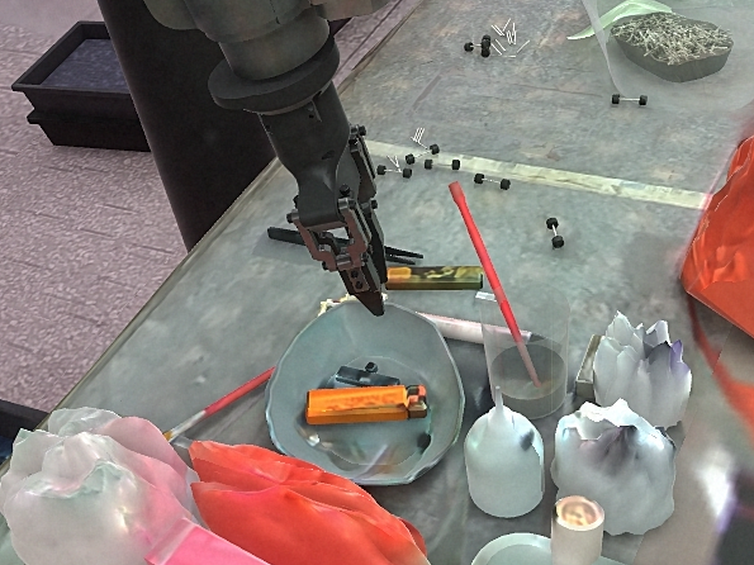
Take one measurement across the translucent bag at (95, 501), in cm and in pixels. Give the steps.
Physical size ≈ 10.7 cm
Opposite edges: (15, 440), (154, 547)
Apparent size = sqrt((154 - 15)^2 + (547 - 440)^2) = 175 px
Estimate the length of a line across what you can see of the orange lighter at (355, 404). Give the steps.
Physical size ≈ 8.2 cm
Opposite edges: (305, 407), (426, 401)
Apparent size = sqrt((426 - 305)^2 + (407 - 401)^2) = 121 px
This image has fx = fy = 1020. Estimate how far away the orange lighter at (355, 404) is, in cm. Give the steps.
Distance = focal length * physical size / apparent size = 1020 * 8.2 / 121 = 69.1 cm
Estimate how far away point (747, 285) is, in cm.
66.8
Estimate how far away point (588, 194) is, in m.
0.824
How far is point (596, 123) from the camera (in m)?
0.887
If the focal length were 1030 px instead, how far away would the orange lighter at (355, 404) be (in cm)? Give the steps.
Distance = focal length * physical size / apparent size = 1030 * 8.2 / 121 = 69.8 cm
